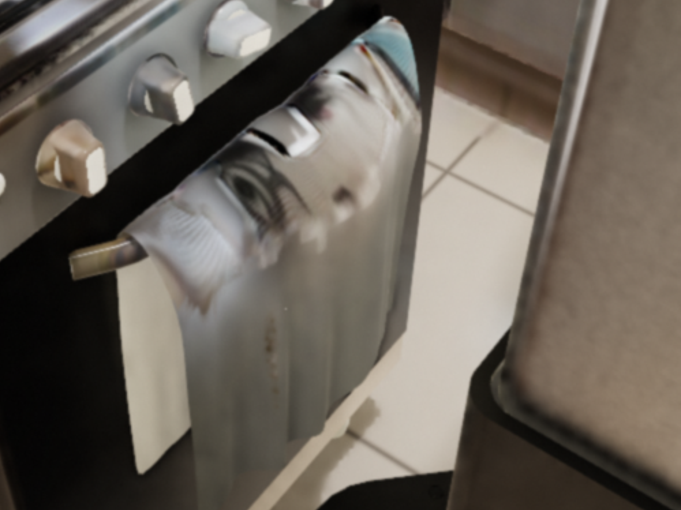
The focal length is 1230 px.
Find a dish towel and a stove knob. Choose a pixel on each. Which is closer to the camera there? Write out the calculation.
Dish towel: at (255, 251), depth ≈ 74.7 cm
Stove knob: at (62, 150), depth ≈ 59.6 cm
Compare the depths: 59.6 < 74.7
Answer: stove knob
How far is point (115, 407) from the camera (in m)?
0.804
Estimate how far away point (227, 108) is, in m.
0.756
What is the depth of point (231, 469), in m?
0.884
